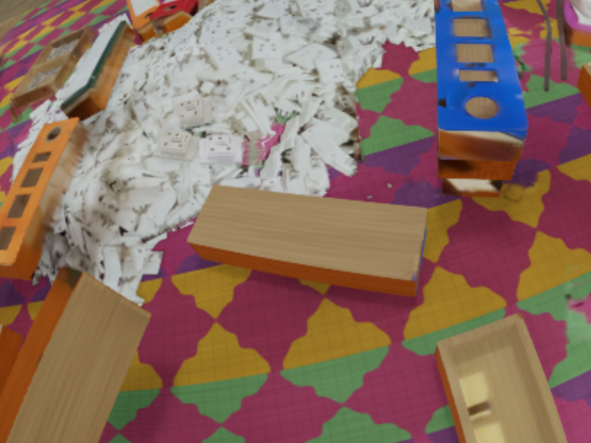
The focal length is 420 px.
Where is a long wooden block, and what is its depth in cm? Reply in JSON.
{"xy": [391, 266], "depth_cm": 36.1}
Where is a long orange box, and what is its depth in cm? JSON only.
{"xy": [41, 143], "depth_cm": 55.5}
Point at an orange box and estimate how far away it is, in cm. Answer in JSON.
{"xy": [73, 159], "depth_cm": 55.2}
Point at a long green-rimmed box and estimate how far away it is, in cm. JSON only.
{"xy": [84, 98], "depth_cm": 60.1}
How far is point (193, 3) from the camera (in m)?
0.80
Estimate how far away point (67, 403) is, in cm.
25.0
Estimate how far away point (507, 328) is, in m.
0.30
